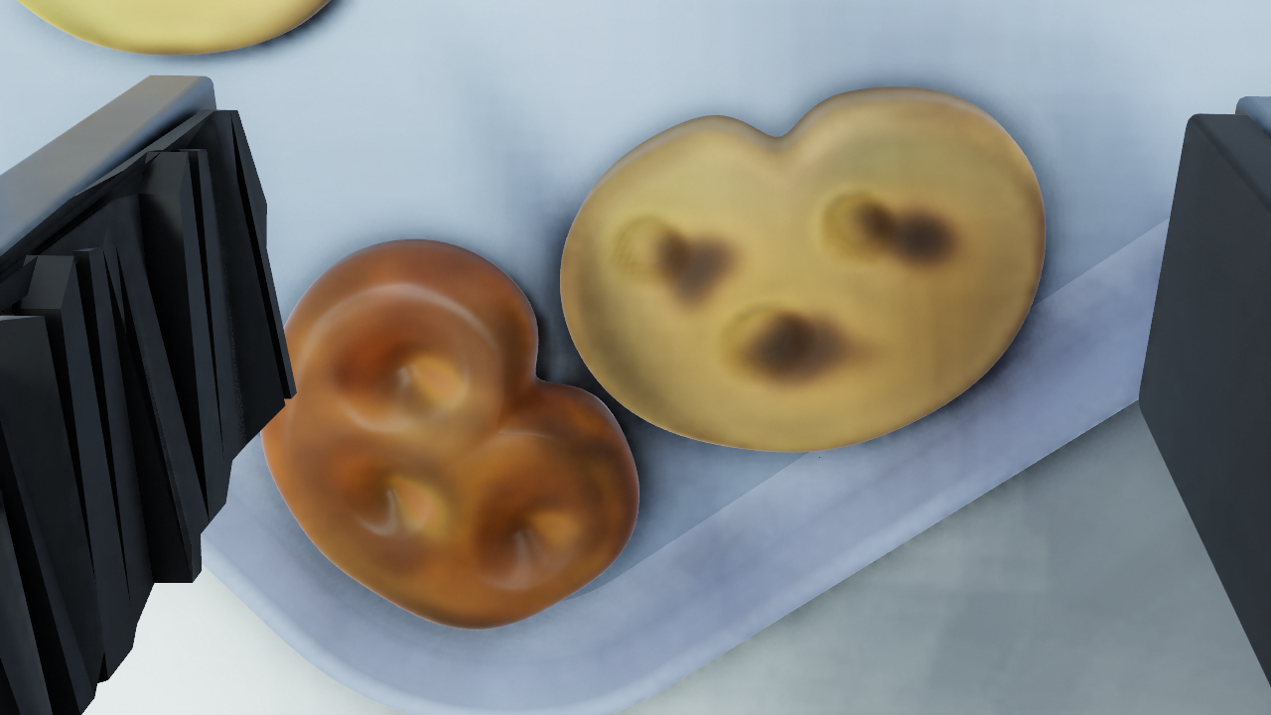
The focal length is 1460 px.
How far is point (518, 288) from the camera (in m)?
0.159
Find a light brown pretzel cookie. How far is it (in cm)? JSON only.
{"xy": [906, 277], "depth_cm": 14.7}
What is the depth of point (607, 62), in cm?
14.9
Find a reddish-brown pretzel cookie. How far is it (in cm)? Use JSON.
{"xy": [423, 460], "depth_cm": 15.9}
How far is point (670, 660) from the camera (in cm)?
16.8
